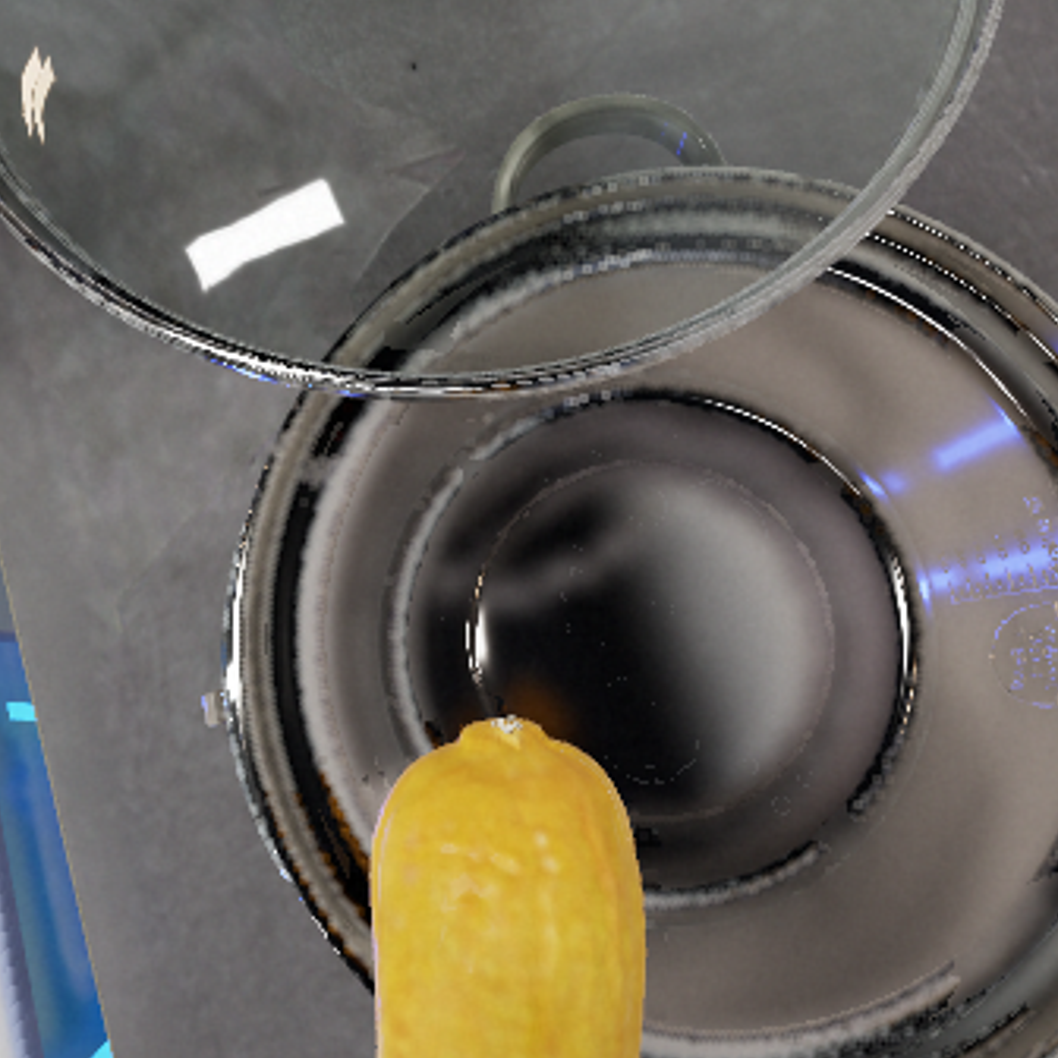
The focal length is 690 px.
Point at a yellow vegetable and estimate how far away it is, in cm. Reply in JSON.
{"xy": [508, 984], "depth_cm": 8.4}
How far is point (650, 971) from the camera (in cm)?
19.2
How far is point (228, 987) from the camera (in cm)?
27.7
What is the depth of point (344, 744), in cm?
17.6
